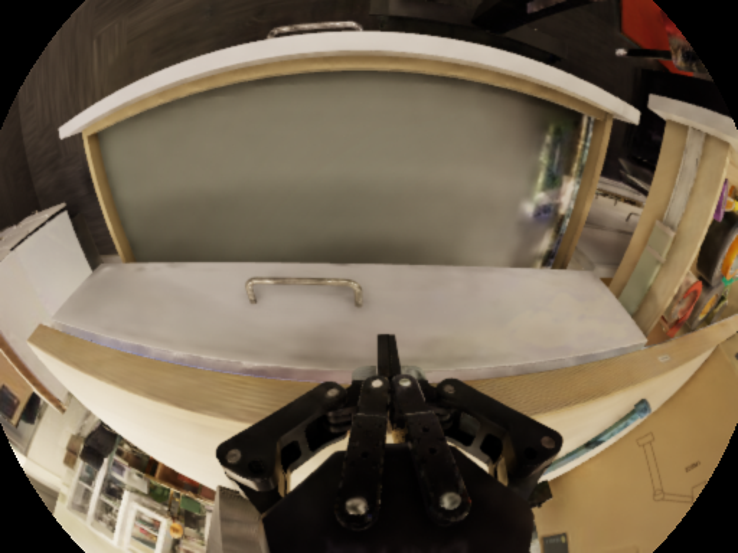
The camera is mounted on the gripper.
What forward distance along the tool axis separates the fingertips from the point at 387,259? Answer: 20.7 cm
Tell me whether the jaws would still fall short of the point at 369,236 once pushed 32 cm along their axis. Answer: no
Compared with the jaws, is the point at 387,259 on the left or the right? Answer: right
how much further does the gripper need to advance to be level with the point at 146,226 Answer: 19.1 cm
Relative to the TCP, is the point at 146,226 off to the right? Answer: no
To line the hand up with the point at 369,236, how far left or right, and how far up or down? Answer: left: 0.8 cm, then up: 2.3 cm
